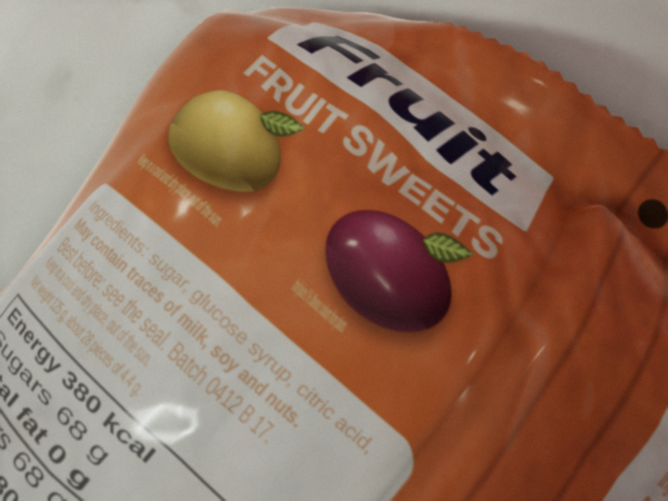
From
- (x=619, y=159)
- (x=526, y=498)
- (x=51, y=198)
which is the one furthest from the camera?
(x=51, y=198)

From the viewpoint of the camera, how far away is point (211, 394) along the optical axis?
0.069 m

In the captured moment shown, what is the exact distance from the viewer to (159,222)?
75 millimetres

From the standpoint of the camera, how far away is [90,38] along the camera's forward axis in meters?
0.132

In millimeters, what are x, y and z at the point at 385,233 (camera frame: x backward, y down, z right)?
(-74, -2, 5)

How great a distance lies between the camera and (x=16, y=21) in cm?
13.2

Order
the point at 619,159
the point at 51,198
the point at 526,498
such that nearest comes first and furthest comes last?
the point at 526,498
the point at 619,159
the point at 51,198

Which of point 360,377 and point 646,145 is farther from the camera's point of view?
point 646,145

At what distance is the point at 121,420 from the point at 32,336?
0.014 m

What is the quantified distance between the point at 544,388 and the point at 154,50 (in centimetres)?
9.7

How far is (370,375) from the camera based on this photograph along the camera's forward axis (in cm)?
7.0

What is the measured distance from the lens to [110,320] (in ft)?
0.236

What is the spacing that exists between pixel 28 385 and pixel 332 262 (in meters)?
0.034

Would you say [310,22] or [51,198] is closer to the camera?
[310,22]

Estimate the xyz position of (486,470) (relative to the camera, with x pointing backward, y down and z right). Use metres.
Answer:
(-0.065, 0.020, 0.014)

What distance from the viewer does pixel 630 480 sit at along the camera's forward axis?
0.071 meters

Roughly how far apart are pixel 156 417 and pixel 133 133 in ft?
0.113

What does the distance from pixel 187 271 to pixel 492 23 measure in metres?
0.092

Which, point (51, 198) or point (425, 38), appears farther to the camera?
point (51, 198)

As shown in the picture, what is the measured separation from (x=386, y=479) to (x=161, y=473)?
0.022 m

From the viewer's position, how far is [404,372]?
7.0cm

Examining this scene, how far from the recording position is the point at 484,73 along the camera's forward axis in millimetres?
92

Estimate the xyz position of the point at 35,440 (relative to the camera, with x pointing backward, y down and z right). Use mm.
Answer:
(-70, 19, -30)
